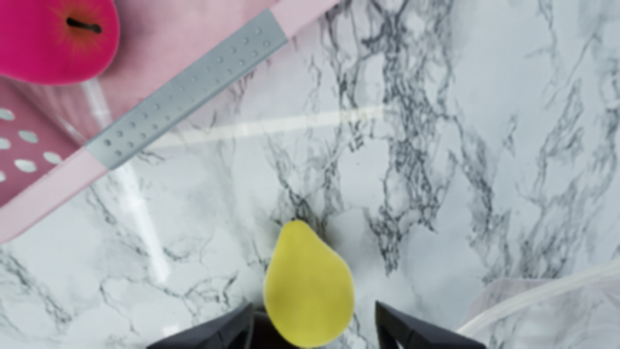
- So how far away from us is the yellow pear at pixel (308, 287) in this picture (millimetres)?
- 161 mm
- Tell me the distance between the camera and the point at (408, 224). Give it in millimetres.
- 222 mm
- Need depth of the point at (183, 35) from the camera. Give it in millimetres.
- 156 mm
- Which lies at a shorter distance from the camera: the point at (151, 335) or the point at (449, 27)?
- the point at (449, 27)
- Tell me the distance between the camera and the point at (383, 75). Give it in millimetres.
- 183 mm
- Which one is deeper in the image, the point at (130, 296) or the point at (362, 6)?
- the point at (130, 296)
